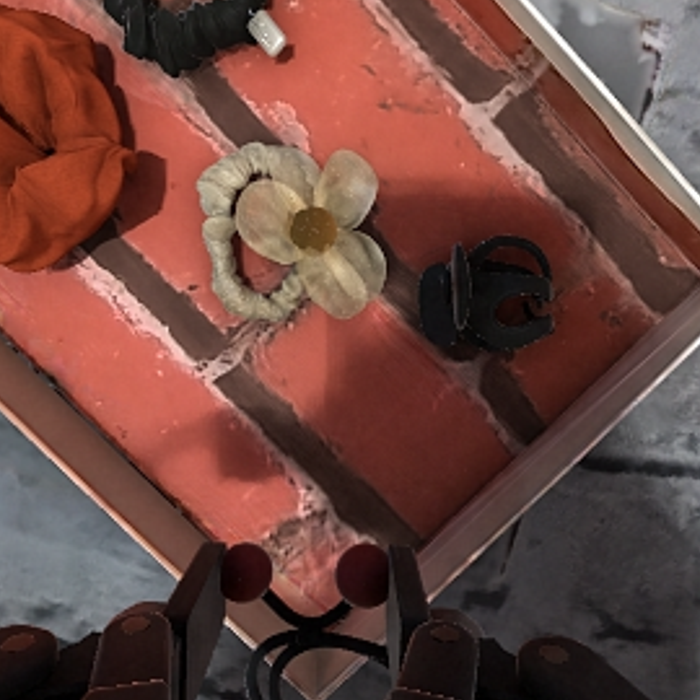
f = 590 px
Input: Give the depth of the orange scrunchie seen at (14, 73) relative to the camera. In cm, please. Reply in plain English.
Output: The distance from the camera to the orange scrunchie seen at (14, 73) is 20.6cm.
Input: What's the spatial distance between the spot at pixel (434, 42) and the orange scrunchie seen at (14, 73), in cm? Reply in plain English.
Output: Measured in 3D, the distance from the spot at pixel (434, 42) to the orange scrunchie seen at (14, 73) is 16.0cm.
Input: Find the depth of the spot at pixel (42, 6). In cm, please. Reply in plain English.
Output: The camera depth at the spot at pixel (42, 6) is 23.3cm.
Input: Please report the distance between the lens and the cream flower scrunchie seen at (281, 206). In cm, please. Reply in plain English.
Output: In this image, the depth of the cream flower scrunchie seen at (281, 206) is roughly 22.3cm.
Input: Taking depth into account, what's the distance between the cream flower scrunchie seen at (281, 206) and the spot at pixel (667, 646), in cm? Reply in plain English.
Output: Straight-line distance, the cream flower scrunchie seen at (281, 206) to the spot at pixel (667, 646): 26.1cm.
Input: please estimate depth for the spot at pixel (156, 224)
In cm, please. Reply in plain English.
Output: From the viewpoint of this photo, the spot at pixel (156, 224) is 24.3cm away.
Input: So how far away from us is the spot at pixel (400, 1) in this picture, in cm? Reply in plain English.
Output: The range from the camera to the spot at pixel (400, 1) is 23.7cm.
